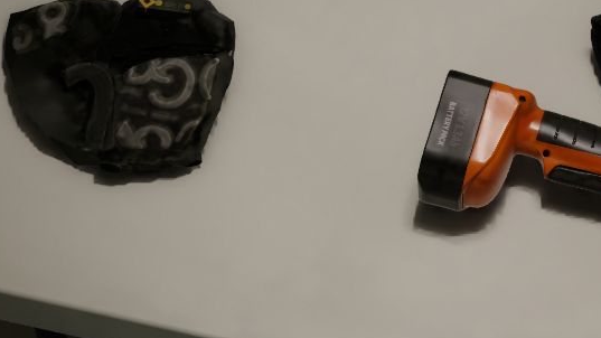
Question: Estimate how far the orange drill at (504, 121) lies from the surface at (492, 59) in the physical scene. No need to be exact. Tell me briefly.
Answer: Approximately 14 cm.

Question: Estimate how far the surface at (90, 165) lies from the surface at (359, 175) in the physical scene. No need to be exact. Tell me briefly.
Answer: Around 23 cm, point to point.

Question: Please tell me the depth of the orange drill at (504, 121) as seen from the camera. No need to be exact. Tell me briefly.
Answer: 231 cm or so.

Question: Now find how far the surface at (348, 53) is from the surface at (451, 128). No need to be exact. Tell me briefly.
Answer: ~17 cm

